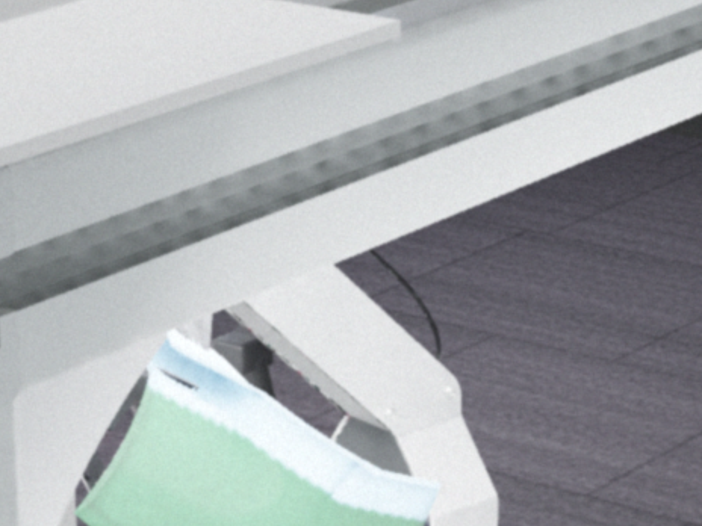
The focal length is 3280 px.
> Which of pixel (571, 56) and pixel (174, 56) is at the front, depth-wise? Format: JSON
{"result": "pixel (174, 56)"}
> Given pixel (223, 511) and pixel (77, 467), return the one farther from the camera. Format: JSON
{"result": "pixel (223, 511)"}
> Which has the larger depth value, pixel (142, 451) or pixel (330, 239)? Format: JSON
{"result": "pixel (142, 451)"}
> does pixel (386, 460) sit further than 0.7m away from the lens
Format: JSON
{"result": true}
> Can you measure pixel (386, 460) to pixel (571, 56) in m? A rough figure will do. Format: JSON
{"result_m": 0.69}
